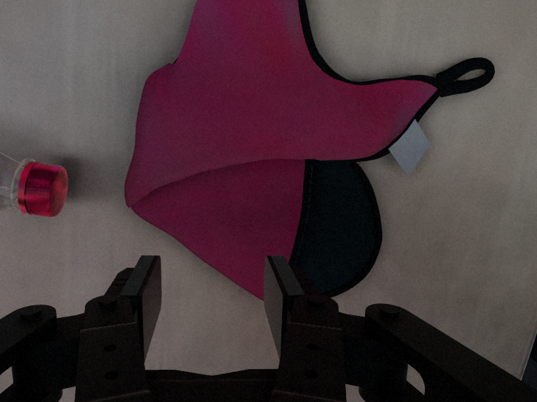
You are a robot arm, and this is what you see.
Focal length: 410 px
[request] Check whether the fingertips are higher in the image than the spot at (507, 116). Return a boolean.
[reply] False.
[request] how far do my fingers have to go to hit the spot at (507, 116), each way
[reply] 18.6 cm to the right; 6.0 cm up; 11.5 cm forward.
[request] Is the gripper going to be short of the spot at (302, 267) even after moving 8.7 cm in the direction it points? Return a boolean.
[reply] True
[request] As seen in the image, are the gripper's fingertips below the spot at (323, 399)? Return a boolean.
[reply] False.
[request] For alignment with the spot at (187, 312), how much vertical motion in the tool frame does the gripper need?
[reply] 7.5 cm down.
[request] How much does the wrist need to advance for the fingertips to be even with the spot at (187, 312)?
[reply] 12.2 cm.
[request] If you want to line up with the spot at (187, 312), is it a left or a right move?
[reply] Left.
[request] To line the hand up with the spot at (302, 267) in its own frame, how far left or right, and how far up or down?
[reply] 6.0 cm to the right; 4.0 cm down.
